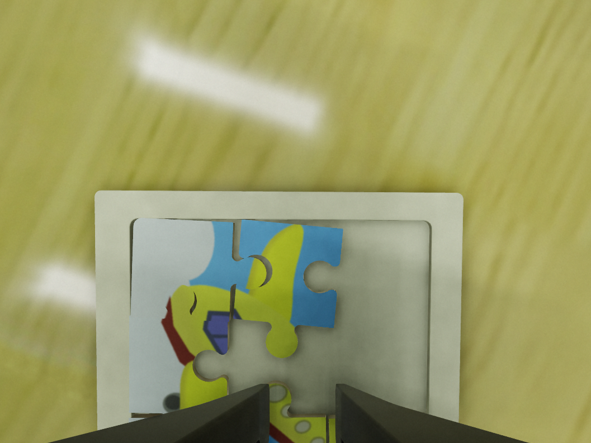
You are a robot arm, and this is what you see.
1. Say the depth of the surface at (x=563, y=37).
Its depth is about 3.7 in.
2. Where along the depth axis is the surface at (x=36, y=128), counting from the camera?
4.0 in or so.
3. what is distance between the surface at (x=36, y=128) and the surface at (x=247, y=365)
My estimate is 3.9 in.
